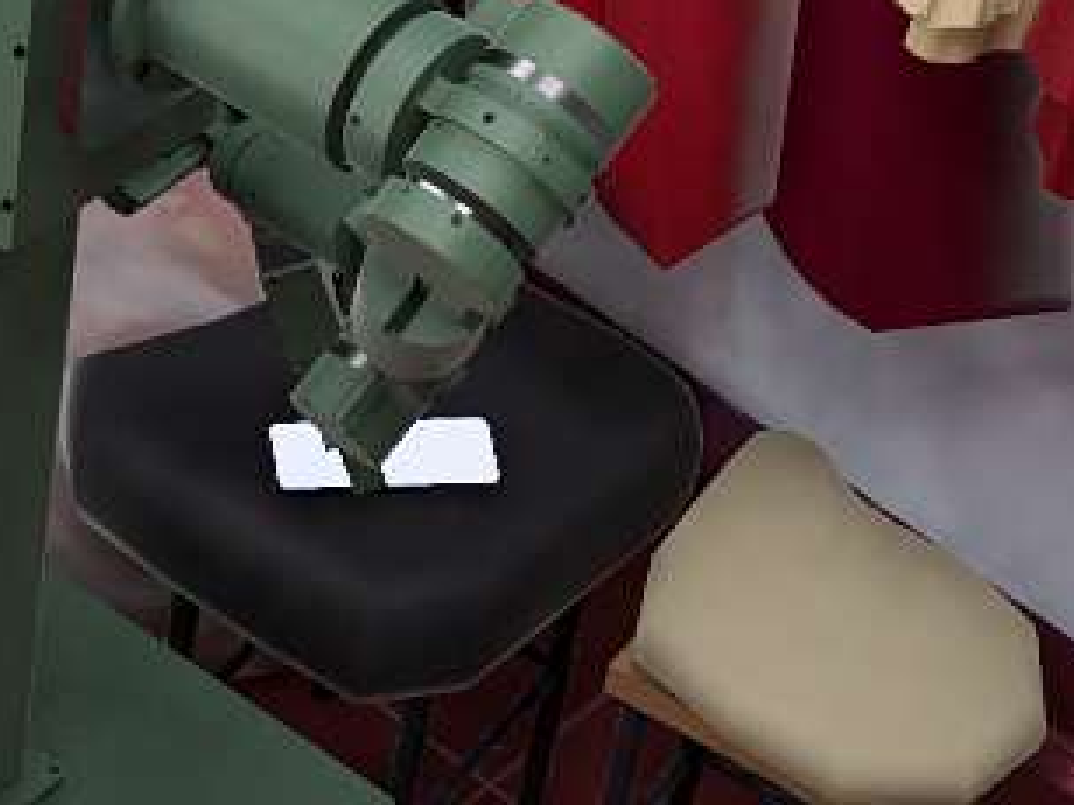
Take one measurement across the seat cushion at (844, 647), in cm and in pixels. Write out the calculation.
Real size ≈ 30.1 cm
Opposite edges: (682, 521), (1003, 772)
Size in the image = √((1003 - 682)² + (772 - 521)²) = 407 px
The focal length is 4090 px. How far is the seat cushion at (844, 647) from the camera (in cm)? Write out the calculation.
Distance = focal length × real size / size in the image = 4090 × 30.1 / 407 = 302.5 cm
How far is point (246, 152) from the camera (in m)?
2.577
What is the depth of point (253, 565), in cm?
286.2
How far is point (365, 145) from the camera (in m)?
2.157
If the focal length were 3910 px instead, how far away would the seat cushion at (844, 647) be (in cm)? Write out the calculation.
Distance = focal length × real size / size in the image = 3910 × 30.1 / 407 = 289.2 cm
